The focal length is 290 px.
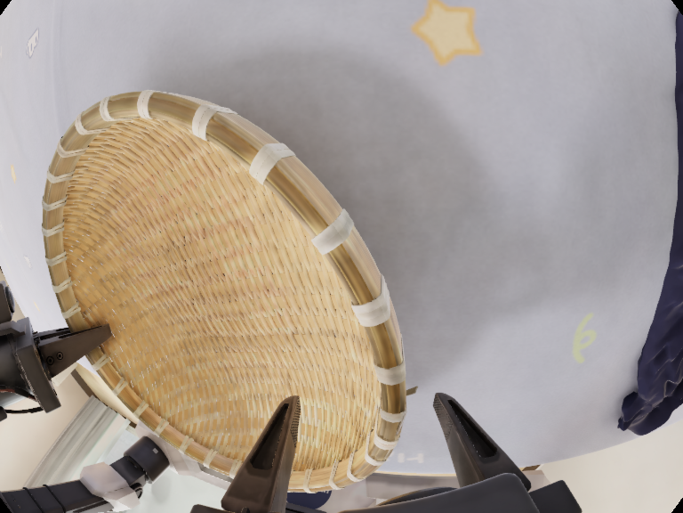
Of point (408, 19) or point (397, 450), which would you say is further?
point (397, 450)

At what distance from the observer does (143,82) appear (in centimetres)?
14.3

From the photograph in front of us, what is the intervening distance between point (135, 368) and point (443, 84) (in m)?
0.330

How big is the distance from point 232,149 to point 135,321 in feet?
0.778

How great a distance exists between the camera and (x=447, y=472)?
28.8 cm

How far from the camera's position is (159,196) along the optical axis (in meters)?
0.167

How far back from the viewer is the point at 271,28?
0.118 metres

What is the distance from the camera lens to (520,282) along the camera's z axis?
6.14 inches

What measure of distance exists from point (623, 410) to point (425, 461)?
24.6 centimetres

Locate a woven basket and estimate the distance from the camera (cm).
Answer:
(262, 174), 7.6 cm

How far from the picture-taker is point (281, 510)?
0.245 ft

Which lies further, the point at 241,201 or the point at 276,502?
the point at 241,201

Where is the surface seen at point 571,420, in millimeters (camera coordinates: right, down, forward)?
(255, 182, 209)

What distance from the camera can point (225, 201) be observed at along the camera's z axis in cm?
15.9

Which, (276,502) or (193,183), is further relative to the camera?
(193,183)

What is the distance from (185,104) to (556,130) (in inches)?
6.60

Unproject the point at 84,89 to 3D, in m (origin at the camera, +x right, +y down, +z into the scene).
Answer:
(-0.229, -0.149, 0.152)

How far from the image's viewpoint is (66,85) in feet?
0.499
